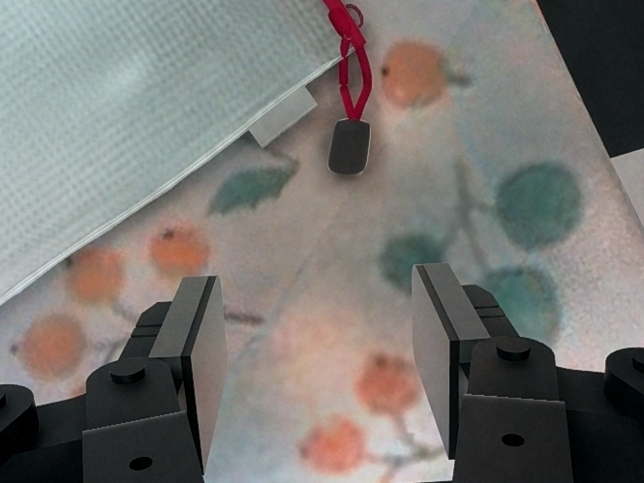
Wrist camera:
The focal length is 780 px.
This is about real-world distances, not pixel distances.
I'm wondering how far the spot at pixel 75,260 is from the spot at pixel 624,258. approx. 19 cm
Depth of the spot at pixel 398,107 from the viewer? approx. 27 cm
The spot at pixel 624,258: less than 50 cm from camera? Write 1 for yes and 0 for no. 1
